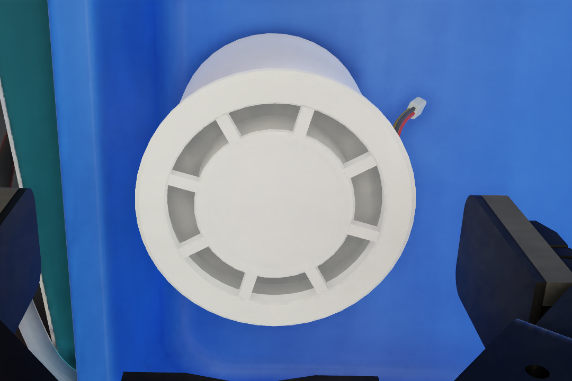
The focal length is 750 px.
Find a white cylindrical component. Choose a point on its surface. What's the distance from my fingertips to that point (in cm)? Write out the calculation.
Where the fingertips would meet: pixel (248, 223), depth ≈ 15.5 cm
White cylindrical component: pixel (298, 223), depth ≈ 15.3 cm
Ahead = object depth - fingertip depth = 15.3 - 15.5 = -0.2 cm
Right of the fingertips ≈ 1.0 cm
Down from the fingertips ≈ 0.0 cm
Total distance = √(ahead² + right² + down²) = √((-0.2)² + 1.0² + 0.0²) = 1.0 cm
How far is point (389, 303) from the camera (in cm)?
22.4
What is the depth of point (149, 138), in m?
0.198
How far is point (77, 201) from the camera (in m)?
0.184
